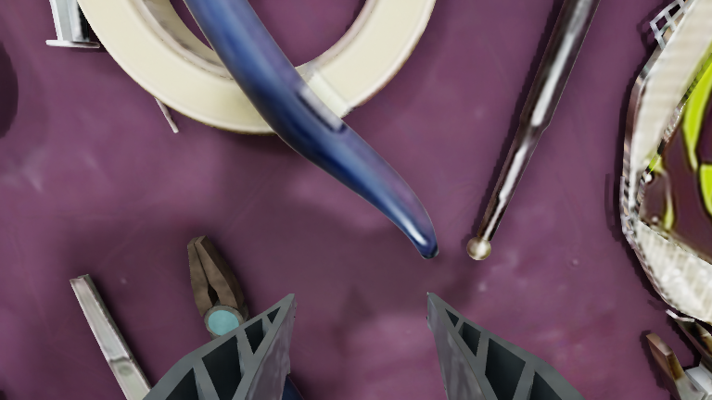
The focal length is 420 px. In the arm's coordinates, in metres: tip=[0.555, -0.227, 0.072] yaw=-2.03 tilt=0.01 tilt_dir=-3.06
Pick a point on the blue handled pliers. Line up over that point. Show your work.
Blue handled pliers: at (229, 309)
Going straight down, the gripper lands at: (359, 236)
Error right in the image ≈ -0.053 m
Error up in the image ≈ -0.027 m
Image right, in the arm's axes = (cos(yaw), sin(yaw)) = (cos(-2.03), sin(-2.03)) = (-0.443, -0.896)
Image up, in the arm's axes = (-sin(yaw), cos(yaw)) = (0.896, -0.443)
Move = error right × image right + error up × image up = -0.053 × (-0.443, -0.896) + (-0.027) × (0.896, -0.443) = (-0.001, 0.059) m
New position = tip + move = (0.555, -0.227) + (-0.001, 0.059) = (0.554, -0.168) m
Distance to move = √((-0.001)² + 0.059²) = 0.059 m
Lined up to begin with (within 0.02 m)? 0.059 ≥ 0.02, so no
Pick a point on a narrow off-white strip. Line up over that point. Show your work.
Narrow off-white strip: at (113, 355)
Going straight down, the gripper lands at: (359, 236)
Error right in the image ≈ -0.109 m
Error up in the image ≈ -0.056 m
Image right, in the arm's axes = (cos(yaw), sin(yaw)) = (cos(-2.03), sin(-2.03)) = (-0.443, -0.896)
Image up, in the arm's axes = (-sin(yaw), cos(yaw)) = (0.896, -0.443)
Move = error right × image right + error up × image up = -0.109 × (-0.443, -0.896) + (-0.056) × (0.896, -0.443) = (-0.002, 0.122) m
New position = tip + move = (0.555, -0.227) + (-0.002, 0.122) = (0.553, -0.105) m
Distance to move = √((-0.002)² + 0.122²) = 0.122 m
Lined up to begin with (within 0.02 m)? 0.122 ≥ 0.02, so no
